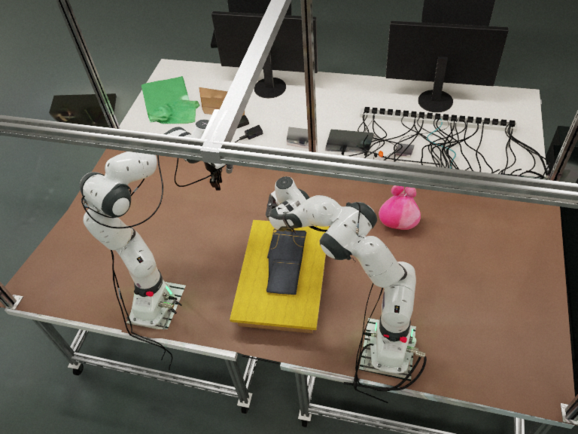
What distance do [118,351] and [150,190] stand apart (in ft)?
3.185

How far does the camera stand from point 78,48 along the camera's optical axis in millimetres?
2712

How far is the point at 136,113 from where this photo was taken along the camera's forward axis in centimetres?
331.7

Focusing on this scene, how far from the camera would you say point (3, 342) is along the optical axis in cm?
320.7

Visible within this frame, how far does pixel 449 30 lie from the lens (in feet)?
9.334

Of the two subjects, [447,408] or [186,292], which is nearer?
[186,292]

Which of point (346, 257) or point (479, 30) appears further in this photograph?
point (479, 30)

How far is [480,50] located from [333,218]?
162.4 centimetres

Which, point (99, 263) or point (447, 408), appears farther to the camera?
point (447, 408)

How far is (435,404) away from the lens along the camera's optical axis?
2.805m

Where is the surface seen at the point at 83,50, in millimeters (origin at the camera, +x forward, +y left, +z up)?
(2713, 1024, 826)

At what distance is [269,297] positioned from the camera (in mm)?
2307

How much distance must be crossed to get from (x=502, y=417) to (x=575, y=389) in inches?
17.14

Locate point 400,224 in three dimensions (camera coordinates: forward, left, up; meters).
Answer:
(2.523, -0.517, -0.033)

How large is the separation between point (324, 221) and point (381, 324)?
1.767ft

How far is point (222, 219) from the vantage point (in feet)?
8.916

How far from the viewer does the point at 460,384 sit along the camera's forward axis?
2.105m
